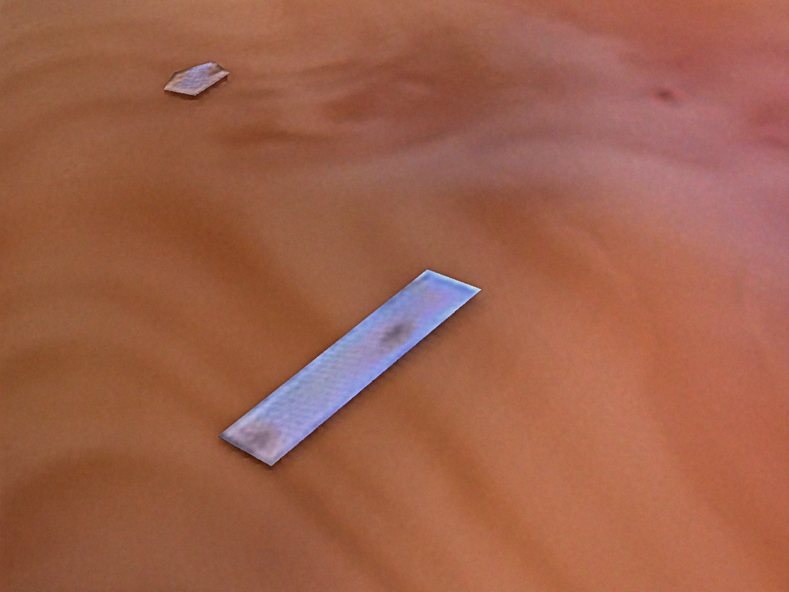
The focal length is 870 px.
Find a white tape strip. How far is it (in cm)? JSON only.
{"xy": [349, 353], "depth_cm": 16.7}
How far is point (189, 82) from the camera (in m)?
0.247
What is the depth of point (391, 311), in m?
0.173
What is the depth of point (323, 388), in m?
0.161
